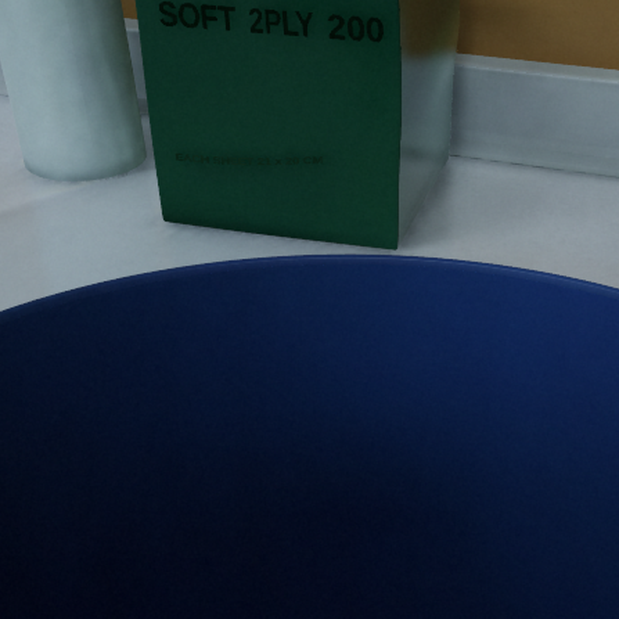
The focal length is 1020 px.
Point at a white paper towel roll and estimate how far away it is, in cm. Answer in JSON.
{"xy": [87, 60], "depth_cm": 49.1}
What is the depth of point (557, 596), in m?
0.114
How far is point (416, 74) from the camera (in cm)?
43.8
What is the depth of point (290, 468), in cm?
11.2
